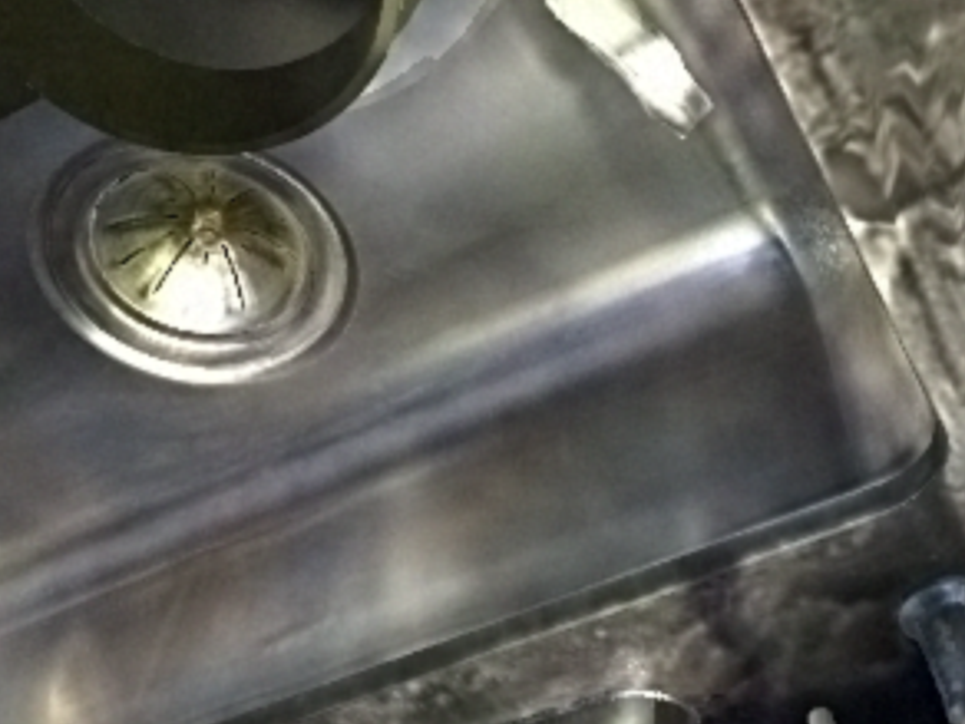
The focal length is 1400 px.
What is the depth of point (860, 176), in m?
0.380
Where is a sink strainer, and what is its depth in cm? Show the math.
Pixel: (186, 223)
Opposite edges: (92, 249), (309, 249)
Size in the image = 309 - 92 = 217 px
Actual size ≈ 8.8 cm
Depth = focal length · actual size / size in the image = 1400 · 8.8 / 217 = 56.8 cm
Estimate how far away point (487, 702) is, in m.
0.518
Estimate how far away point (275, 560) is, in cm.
58.8
